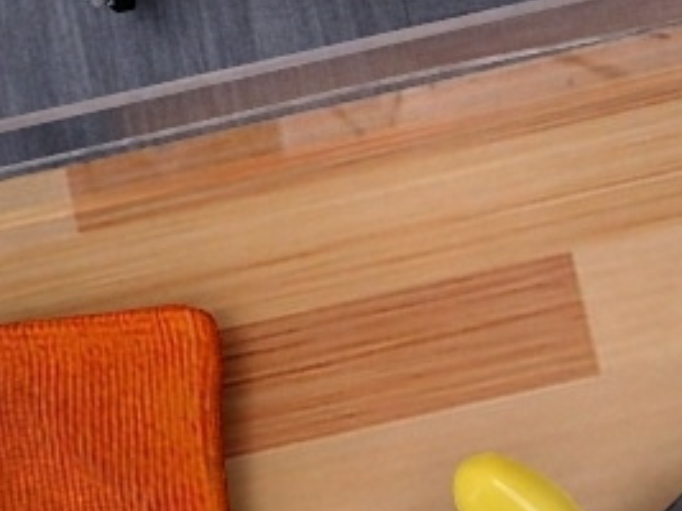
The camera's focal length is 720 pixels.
Operator: how far away is the surface at (77, 333) from the surface at (530, 149)
Tell me briefly.
Robot: 11.6 cm or so.
Operator: how far away is the surface at (121, 11) from the surface at (167, 292)
Tell me briefly.
Robot: 73.5 cm or so.
Operator: how far away is the surface at (282, 463) from the surface at (432, 14)
Tell me briefly.
Robot: 69.4 cm or so.
Operator: Distance of the surface at (116, 417) from the lens? Tell me briefly.
Robot: The depth is 18.6 cm.
Operator: Depth of the surface at (530, 149) from the viewer? Tell me briefly.
Robot: It's roughly 17.3 cm from the lens.
Operator: How far does the camera sit from the surface at (167, 292)? Tell me briefly.
Robot: 19.2 cm.
Operator: The surface at (121, 11) is how far from the camera? Tell me briefly.
Robot: 85.1 cm, roughly.
